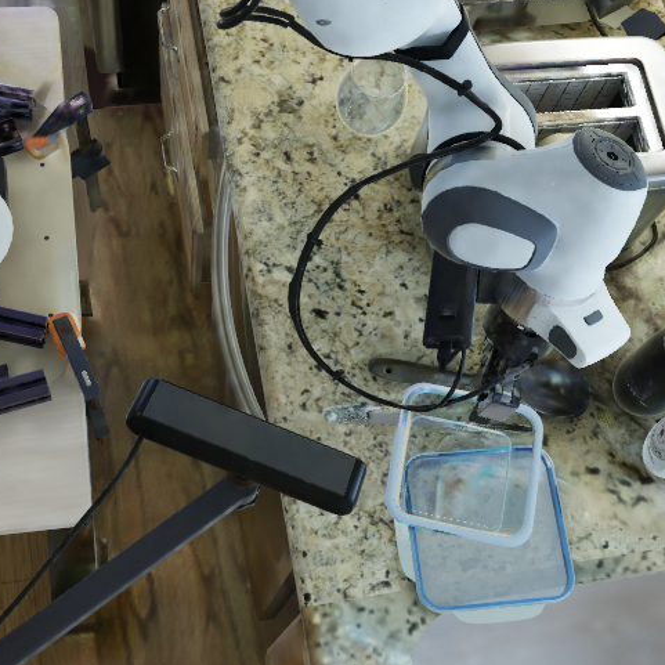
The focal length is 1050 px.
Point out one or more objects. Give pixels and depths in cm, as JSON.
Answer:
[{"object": "clear drinking glass", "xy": [371, 89], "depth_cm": 131.5}]

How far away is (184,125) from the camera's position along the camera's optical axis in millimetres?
1869

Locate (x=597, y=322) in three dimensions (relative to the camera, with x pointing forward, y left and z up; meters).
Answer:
(0.939, -0.236, 0.009)

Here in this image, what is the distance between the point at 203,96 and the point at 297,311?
2.266 feet

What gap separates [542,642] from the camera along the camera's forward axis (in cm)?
133.5

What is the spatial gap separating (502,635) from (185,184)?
0.948 m

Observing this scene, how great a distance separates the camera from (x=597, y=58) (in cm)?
114.7

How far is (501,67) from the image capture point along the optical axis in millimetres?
1130

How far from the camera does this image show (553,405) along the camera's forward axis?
119.7 centimetres

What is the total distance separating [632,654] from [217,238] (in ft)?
2.464

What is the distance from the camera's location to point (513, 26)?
4.483 feet

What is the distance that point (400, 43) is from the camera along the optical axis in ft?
2.482

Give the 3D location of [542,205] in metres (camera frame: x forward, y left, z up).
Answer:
(0.854, -0.170, 0.103)

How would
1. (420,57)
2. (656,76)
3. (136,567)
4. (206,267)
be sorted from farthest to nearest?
(206,267)
(656,76)
(420,57)
(136,567)

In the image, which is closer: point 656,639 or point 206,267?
point 656,639

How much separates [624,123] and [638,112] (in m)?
0.022

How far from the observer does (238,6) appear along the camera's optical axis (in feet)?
2.392

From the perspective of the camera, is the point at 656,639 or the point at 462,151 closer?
the point at 462,151
